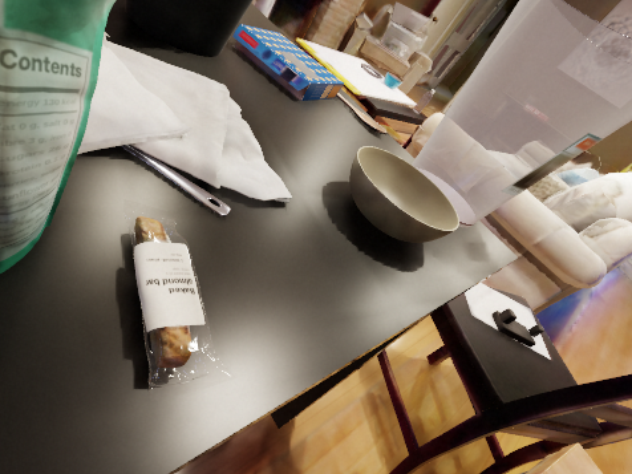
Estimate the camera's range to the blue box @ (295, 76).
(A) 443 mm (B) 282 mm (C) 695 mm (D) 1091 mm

C

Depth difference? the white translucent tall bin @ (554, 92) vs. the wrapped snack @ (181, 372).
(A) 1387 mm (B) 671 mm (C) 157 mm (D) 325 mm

D

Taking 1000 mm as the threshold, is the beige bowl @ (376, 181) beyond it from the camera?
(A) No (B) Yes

A

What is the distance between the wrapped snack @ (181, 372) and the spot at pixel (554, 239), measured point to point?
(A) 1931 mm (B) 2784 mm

A

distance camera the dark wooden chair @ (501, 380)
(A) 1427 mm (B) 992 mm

B

